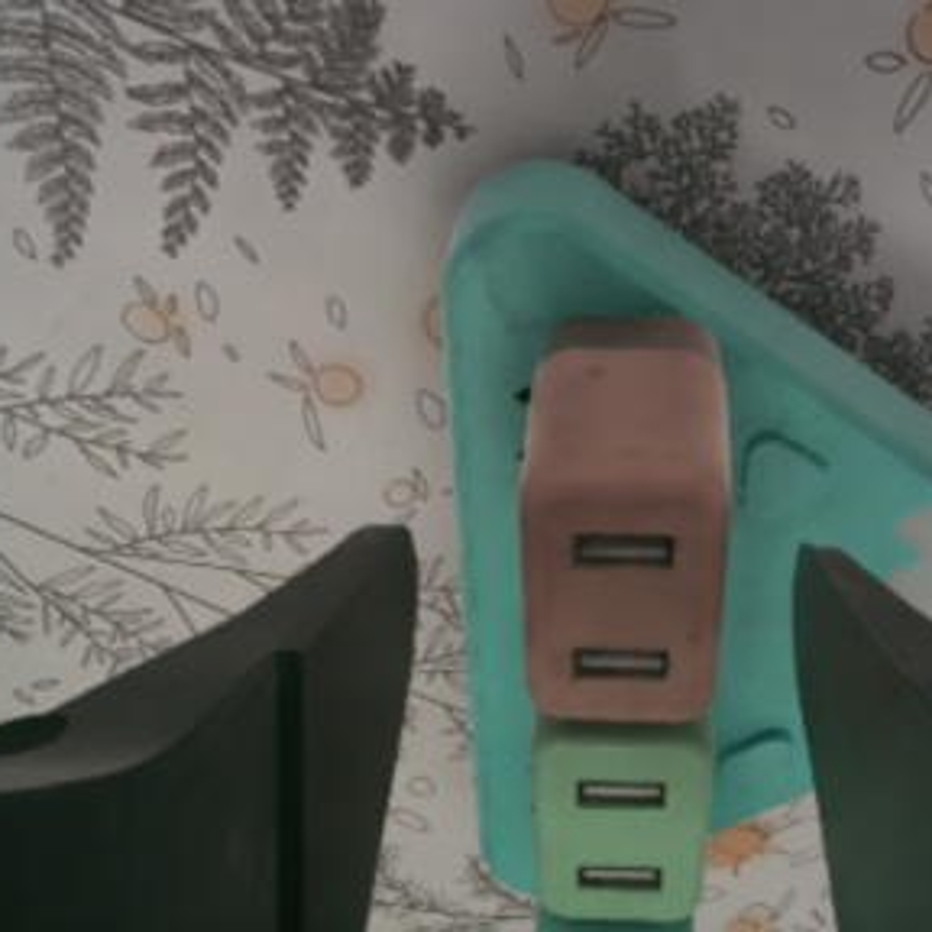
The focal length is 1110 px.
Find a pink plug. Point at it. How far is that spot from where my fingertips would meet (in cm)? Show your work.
Where the fingertips would meet: pixel (600, 527), depth ~ 14.3 cm
Pink plug: pixel (619, 658), depth ~ 14.6 cm
Forward = object depth - fingertip depth = 14.6 - 14.3 = 0.3 cm
Right of the fingertips ~ 0.3 cm
Down from the fingertips ~ 1.7 cm
Straight-line distance = sqrt(forward**2 + right**2 + down**2) = sqrt(0.3**2 + 0.3**2 + 1.7**2) = 1.8 cm
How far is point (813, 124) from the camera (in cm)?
19.4
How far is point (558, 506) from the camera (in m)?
0.13
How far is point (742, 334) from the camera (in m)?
0.17
